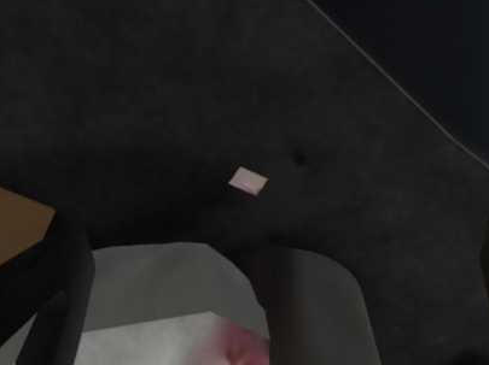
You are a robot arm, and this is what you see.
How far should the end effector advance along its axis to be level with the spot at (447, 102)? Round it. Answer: Still 4 inches.
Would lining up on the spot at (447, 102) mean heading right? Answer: Yes
